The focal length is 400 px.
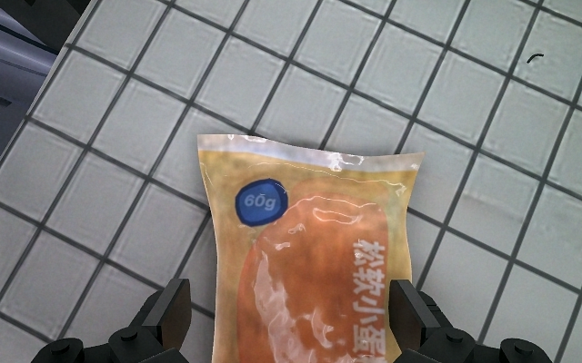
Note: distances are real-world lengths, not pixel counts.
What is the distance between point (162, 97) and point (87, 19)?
0.065m

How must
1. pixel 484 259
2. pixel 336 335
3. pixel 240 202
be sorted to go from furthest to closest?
pixel 484 259, pixel 240 202, pixel 336 335

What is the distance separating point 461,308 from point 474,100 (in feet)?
0.371

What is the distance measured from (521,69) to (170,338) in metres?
0.226

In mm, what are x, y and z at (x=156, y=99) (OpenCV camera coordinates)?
(-75, -46, 222)

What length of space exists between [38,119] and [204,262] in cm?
12.2

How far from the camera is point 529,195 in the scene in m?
0.214

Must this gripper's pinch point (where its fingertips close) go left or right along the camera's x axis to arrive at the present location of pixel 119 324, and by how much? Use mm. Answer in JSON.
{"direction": "left", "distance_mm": 87}

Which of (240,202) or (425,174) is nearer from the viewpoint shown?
(240,202)

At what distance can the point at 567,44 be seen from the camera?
228mm

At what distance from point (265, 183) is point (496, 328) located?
5.47 inches

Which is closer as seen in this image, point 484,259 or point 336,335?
point 336,335

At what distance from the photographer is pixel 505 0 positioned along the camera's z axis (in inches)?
9.13

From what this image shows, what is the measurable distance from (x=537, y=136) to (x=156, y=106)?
211mm

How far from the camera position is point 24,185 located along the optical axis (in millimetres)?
214

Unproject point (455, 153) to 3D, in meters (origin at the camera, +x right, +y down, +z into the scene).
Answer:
(0.090, -0.015, 0.217)

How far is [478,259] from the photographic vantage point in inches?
8.21

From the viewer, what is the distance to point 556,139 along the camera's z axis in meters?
0.219

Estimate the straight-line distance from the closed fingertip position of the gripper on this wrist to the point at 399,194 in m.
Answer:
0.069

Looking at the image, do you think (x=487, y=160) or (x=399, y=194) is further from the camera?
(x=487, y=160)

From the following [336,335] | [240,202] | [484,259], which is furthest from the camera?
[484,259]

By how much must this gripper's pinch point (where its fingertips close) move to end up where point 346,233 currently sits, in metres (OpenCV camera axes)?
(0.025, -0.026, 0.001)

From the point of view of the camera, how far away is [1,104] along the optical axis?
0.386m

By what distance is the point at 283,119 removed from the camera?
0.220 meters

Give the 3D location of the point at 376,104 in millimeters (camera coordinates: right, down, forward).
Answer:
(47, -43, 222)

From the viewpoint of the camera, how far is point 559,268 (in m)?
0.208

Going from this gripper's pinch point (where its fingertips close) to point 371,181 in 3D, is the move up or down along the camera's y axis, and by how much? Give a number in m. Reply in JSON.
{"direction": "up", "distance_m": 0.049}
